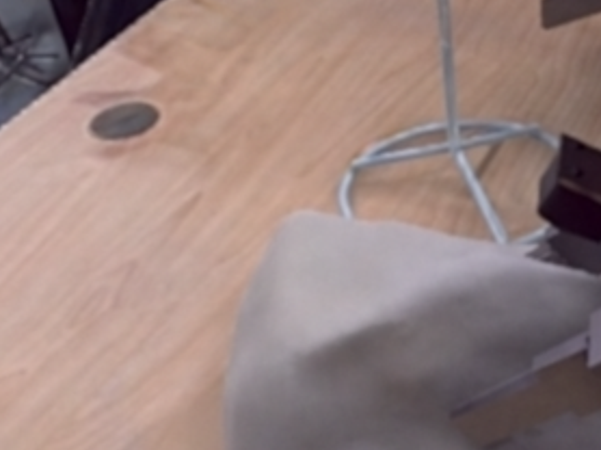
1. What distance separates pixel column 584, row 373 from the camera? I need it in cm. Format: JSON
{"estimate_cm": 37.4}
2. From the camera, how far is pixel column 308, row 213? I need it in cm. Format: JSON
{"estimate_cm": 48.5}
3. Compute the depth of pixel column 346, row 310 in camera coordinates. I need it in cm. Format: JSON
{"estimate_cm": 40.3}
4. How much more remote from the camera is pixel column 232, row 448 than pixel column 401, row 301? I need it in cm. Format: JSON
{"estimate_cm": 6.0}
